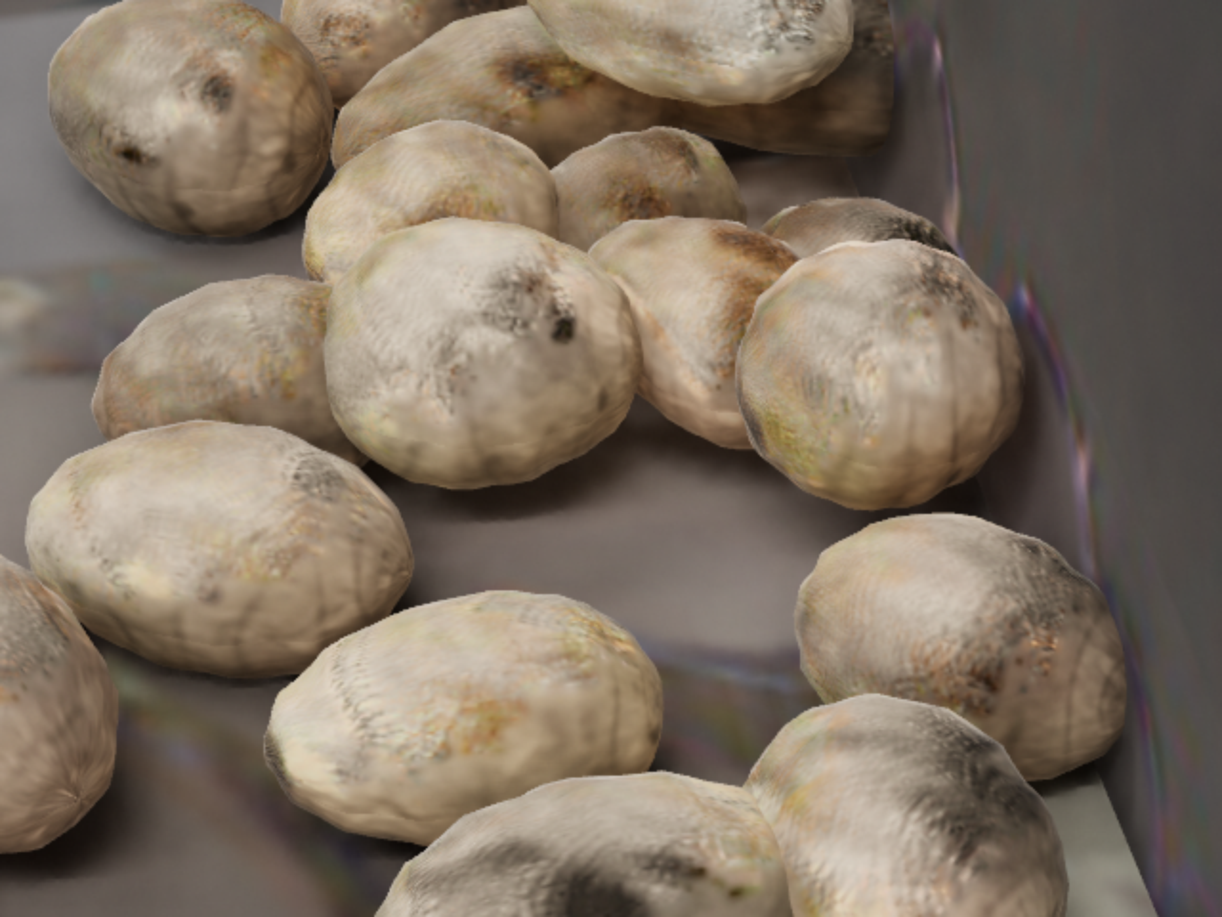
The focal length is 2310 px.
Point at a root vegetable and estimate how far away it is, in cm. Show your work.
Location: (191, 71)
Endpoints: (49, 118), (331, 118)
Size in the image = 331 - 49 = 282 px
Actual size ≈ 5.3 cm
Depth = focal length × actual size / size in the image = 2310 × 5.3 / 282 = 43.4 cm
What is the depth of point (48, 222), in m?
0.45
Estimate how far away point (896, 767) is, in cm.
30.6
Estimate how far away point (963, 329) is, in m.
0.35
